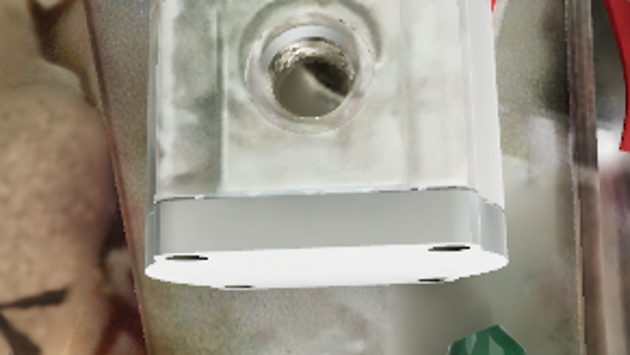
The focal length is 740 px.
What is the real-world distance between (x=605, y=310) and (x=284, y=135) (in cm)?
12.7

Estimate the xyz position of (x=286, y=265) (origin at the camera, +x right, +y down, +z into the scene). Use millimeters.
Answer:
(-7, 23, 195)

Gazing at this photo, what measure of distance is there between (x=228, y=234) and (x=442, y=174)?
0.052 metres

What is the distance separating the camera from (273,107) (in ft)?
0.587

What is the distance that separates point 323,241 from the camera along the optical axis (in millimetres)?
169

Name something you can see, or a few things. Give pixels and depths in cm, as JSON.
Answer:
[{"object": "red handled pliers", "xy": [628, 27], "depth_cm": 26.1}]

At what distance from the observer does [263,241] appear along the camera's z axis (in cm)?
17.1

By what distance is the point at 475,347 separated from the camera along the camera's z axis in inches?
8.57

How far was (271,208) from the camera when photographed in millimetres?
173

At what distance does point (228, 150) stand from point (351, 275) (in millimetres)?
65

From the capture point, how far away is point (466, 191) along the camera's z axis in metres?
0.170

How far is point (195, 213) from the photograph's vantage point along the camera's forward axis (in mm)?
174

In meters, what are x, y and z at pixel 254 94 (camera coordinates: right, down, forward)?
(-0.014, -0.019, 0.179)

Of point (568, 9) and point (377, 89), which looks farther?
point (568, 9)

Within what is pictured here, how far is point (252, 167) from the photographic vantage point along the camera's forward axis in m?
0.174

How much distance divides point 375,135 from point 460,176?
0.86 inches
